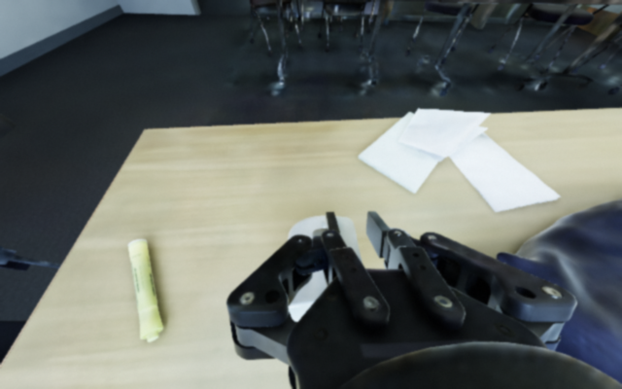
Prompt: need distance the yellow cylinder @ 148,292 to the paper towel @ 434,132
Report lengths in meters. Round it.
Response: Roughly 0.50 m

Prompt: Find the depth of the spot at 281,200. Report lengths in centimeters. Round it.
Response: Roughly 31 cm

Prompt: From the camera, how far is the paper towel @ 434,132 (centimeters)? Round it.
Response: Roughly 36 cm

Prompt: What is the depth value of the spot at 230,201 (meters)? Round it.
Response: Roughly 0.31 m

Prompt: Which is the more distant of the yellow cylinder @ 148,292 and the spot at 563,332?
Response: The yellow cylinder @ 148,292

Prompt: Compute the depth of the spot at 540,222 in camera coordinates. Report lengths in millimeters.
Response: Roughly 295 mm

